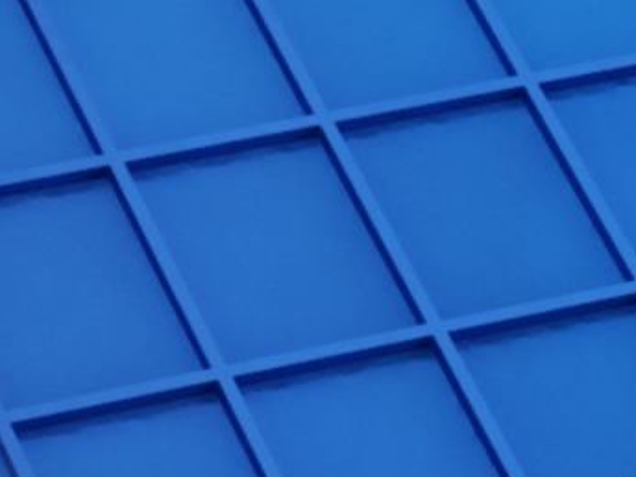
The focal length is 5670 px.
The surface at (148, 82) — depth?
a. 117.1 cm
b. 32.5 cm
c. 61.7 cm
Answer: c
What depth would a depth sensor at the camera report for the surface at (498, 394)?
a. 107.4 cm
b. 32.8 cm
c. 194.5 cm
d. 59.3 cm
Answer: d
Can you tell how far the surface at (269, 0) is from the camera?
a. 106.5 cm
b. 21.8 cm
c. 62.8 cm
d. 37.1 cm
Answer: c
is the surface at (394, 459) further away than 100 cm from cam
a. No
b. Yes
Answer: a
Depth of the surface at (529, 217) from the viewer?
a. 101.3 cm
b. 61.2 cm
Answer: b
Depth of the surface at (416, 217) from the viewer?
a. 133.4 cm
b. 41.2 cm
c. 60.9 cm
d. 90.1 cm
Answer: c
